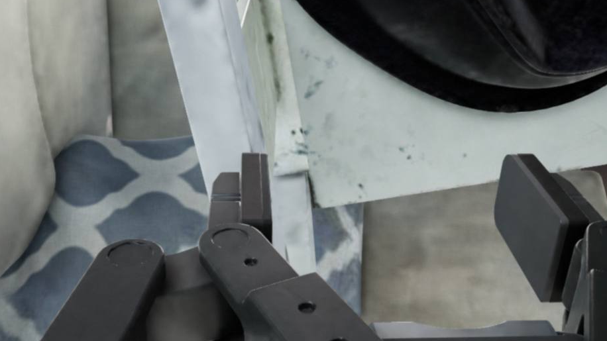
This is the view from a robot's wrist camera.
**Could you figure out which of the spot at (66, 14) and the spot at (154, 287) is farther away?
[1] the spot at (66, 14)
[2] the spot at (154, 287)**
1

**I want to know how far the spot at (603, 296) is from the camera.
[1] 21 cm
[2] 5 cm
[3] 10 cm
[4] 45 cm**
3

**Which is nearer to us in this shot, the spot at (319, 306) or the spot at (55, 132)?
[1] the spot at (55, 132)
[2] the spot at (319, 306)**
2

